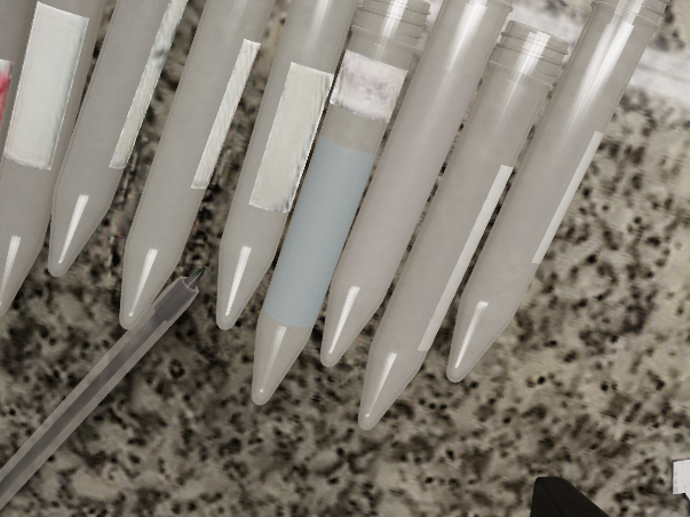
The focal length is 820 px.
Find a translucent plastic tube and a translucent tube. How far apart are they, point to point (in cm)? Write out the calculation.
Translucent plastic tube: pixel (496, 129), depth ≈ 20.6 cm
Translucent tube: pixel (412, 154), depth ≈ 20.8 cm
Gap across the image ≈ 2.2 cm
Depth gap = 20.8 − 20.6 = 0.2 cm
Distance = √(gap across the image² + depth gap²) = √(2.2² + 0.2²) = 2.2 cm
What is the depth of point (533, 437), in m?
0.244
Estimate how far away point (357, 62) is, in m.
0.204
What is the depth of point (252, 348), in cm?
23.9
